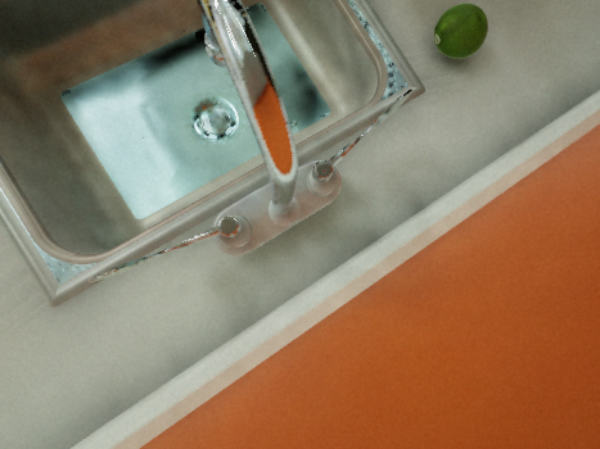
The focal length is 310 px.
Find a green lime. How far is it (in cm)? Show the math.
Pixel: (465, 39)
Edge pixels: (443, 13), (479, 48)
Size in pixels = √((479 - 443)² + (48 - 13)²) = 50 px
Actual size ≈ 6.0 cm
Depth = focal length · actual size / size in pixels = 310 · 6.0 / 50 = 37.2 cm
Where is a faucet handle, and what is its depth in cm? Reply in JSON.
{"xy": [325, 172], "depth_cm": 29.6}
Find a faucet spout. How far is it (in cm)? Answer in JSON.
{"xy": [262, 101], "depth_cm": 12.2}
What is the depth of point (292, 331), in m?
0.24
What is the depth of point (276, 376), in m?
0.19
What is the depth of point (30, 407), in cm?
29.6
